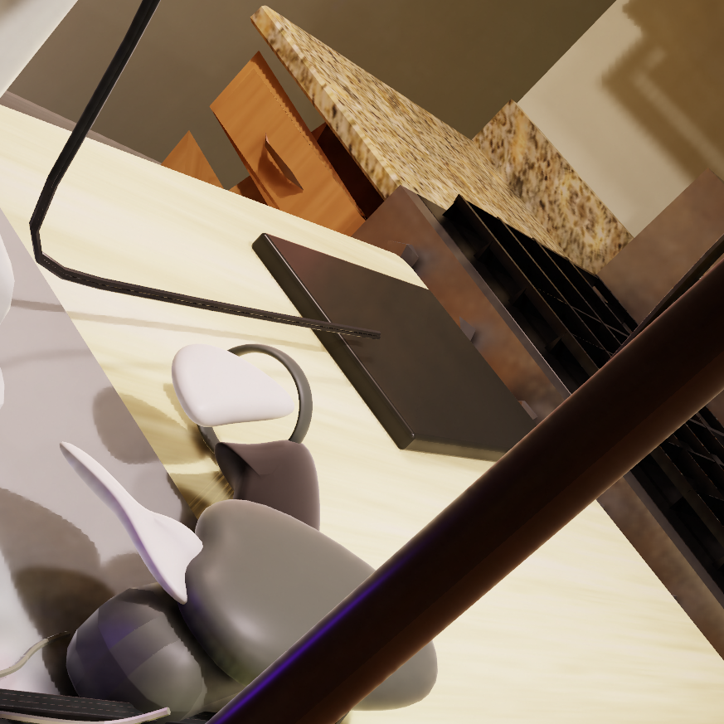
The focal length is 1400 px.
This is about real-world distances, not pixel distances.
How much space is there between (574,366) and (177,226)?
0.761m

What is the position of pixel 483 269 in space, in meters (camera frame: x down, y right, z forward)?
(-0.121, 0.159, 1.833)

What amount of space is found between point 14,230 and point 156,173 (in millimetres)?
306

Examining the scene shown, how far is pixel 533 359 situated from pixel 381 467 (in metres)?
0.587

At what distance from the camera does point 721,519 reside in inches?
68.12

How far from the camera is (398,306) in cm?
141.6

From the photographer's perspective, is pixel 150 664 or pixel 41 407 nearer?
pixel 150 664

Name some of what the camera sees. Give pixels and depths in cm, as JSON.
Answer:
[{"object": "white rounded handle", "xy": [224, 397], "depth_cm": 80.6}]

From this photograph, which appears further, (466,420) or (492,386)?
(492,386)

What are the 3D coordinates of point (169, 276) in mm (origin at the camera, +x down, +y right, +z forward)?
(-67, -150, 1091)

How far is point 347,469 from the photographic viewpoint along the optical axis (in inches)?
42.06

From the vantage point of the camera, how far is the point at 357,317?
1291 millimetres

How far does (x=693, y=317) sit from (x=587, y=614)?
2.895 ft

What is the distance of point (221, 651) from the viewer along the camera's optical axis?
2.029ft

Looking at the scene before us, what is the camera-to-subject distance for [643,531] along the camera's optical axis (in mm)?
1547

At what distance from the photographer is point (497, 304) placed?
1742 millimetres

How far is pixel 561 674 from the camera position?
1081mm

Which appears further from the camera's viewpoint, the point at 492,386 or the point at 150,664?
the point at 492,386
